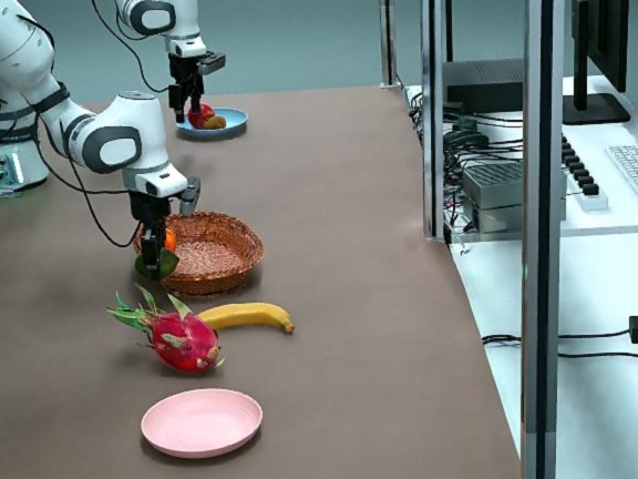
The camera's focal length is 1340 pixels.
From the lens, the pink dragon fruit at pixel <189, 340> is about 2.36 metres away.
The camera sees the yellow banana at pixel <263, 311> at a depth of 2.55 metres.
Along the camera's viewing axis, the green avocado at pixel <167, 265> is 2.56 metres out.
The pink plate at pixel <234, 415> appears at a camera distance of 2.25 metres.
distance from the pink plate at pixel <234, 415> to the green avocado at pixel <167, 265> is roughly 0.42 metres
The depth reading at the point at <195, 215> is 2.92 metres.
